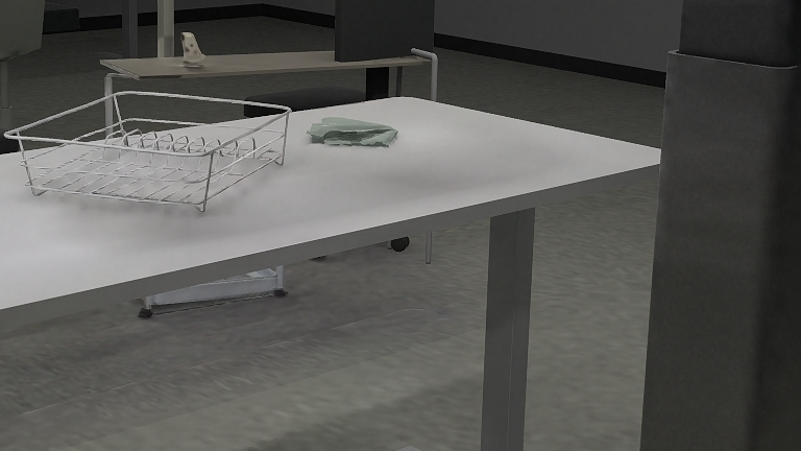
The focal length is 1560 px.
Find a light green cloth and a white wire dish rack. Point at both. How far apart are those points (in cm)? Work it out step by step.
Light green cloth: pixel (349, 135), depth ≈ 269.3 cm
White wire dish rack: pixel (126, 145), depth ≈ 249.5 cm
Difference in the image plane ≈ 35.2 cm
Depth difference = 269.3 − 249.5 = 19.8 cm
Total distance = √(difference in the image plane² + depth difference²) = √(35.2² + 19.8²) = 40.4 cm
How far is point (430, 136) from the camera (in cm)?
273.3
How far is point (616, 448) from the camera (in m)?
3.348
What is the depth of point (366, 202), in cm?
226.4
